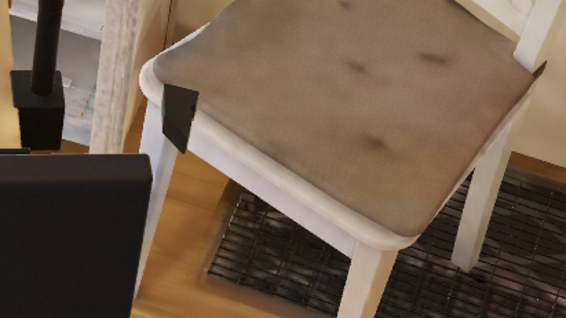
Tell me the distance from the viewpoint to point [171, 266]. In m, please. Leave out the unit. 3.15
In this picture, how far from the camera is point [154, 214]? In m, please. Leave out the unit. 2.95
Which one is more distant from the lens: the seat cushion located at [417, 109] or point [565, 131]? point [565, 131]
